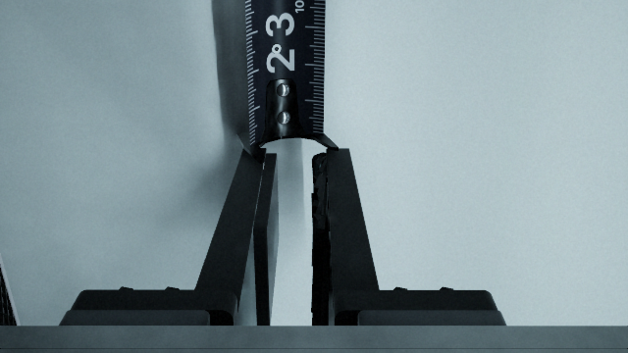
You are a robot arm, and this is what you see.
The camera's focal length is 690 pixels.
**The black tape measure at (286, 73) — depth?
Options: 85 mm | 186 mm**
186 mm

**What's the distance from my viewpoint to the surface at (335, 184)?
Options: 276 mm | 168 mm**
168 mm

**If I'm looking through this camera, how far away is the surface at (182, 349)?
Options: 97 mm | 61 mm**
97 mm

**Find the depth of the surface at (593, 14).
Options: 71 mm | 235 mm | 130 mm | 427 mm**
235 mm

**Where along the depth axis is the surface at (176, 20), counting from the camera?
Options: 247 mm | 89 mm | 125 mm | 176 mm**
176 mm

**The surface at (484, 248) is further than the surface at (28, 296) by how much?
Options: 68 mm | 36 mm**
68 mm

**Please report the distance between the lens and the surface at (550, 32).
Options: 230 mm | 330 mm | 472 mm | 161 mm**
230 mm

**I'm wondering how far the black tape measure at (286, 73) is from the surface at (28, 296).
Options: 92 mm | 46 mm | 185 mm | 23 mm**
92 mm

